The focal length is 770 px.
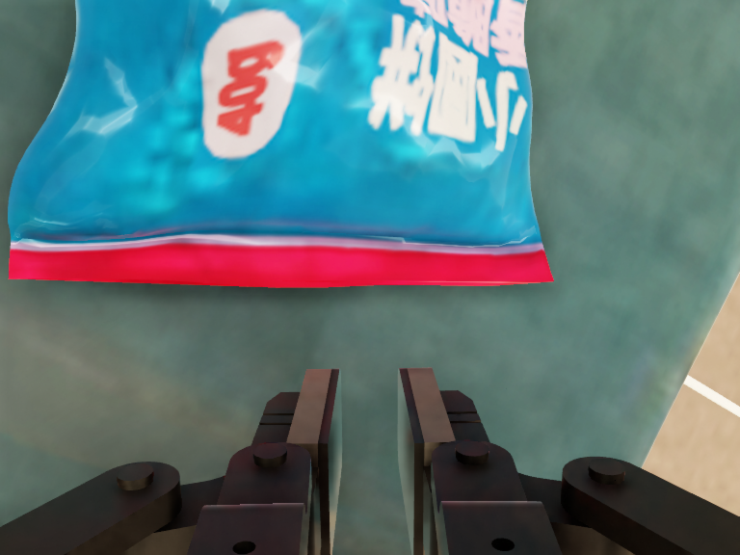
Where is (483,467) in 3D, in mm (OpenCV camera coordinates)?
(16, 27, 110)

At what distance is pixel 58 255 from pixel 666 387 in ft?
0.599

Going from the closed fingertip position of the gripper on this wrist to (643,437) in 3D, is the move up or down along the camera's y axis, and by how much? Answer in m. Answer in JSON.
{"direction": "down", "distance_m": 0.021}

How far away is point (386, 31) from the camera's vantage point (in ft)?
0.487

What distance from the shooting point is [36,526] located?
96 mm

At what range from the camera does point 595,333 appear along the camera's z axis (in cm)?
22.9

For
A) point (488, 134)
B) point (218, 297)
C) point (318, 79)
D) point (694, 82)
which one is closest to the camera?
point (318, 79)

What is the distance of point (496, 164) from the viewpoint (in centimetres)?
17.2

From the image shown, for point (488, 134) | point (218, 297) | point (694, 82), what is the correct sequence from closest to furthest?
point (488, 134), point (218, 297), point (694, 82)

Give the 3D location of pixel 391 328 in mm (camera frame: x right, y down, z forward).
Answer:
(6, 14, 207)

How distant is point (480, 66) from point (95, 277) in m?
0.090

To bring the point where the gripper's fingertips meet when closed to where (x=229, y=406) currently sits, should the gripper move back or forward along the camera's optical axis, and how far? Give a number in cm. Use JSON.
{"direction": "forward", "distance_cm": 4.4}

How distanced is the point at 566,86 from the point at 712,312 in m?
0.088

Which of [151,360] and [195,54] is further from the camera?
[151,360]

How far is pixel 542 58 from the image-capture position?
210 mm

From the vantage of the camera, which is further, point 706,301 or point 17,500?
point 706,301

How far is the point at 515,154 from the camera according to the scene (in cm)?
17.4

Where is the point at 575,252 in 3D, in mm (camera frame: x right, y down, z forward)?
(60, -7, 222)

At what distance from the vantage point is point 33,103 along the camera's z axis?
0.171m

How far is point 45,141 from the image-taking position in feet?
0.466

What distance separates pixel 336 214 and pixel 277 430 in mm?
50

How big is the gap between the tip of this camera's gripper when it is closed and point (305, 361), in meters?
0.052

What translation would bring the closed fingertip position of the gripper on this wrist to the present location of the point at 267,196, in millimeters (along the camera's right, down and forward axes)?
(-21, -46, 3)

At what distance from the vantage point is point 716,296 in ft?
0.792

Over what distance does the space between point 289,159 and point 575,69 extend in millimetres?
103

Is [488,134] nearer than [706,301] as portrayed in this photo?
Yes

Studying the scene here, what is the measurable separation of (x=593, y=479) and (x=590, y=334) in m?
0.127
